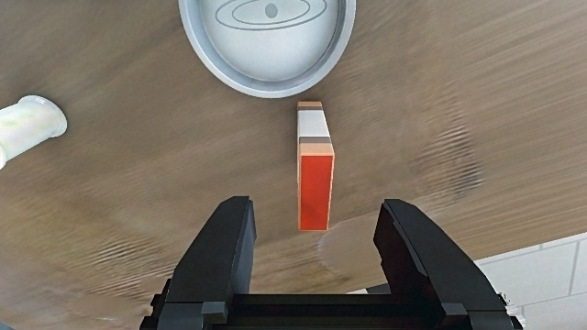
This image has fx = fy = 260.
Q1. Can you tell me which is farther away, pixel (442,170) or the white spool at (38,119)?
A1. Pixel (442,170).

Q2. Find which of pixel (310,16) and pixel (376,176) lies farther from the camera.
A2. Pixel (376,176).

Q3. depth of pixel (557,205)
A3. 22.4 cm.

Q4. What distance is pixel (141,227) from the camera at?
A4. 23.9 cm.

Q5. Need depth of pixel (446,317) from the camera.
A5. 6.4 cm.

Q6. What's the range from the camera to pixel (338,82)?
A6. 17.0 cm.

Q7. how far is pixel (310,16) from pixel (338,82) in real life
A7. 7.2 cm.

